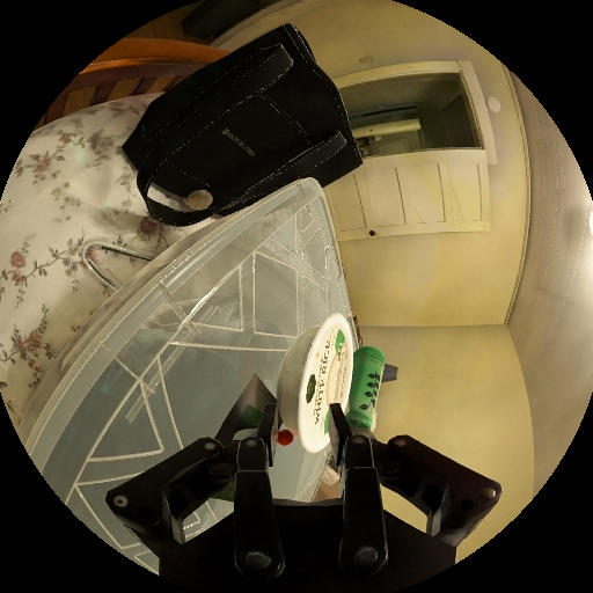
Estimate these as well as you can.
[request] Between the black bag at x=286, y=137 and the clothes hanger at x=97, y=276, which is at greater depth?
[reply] Measured from the camera, the farther of the black bag at x=286, y=137 and the clothes hanger at x=97, y=276 is the black bag.
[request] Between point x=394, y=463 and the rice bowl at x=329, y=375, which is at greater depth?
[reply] Measured from the camera, the farther of point x=394, y=463 and the rice bowl at x=329, y=375 is the rice bowl at x=329, y=375.
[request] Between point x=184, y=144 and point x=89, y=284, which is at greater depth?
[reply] Measured from the camera, the farther of point x=184, y=144 and point x=89, y=284 is point x=89, y=284.
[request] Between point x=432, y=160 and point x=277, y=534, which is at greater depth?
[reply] Measured from the camera, the farther of point x=432, y=160 and point x=277, y=534 is point x=432, y=160.
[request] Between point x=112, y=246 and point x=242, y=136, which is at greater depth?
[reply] Measured from the camera, the farther of point x=112, y=246 and point x=242, y=136 is point x=242, y=136.
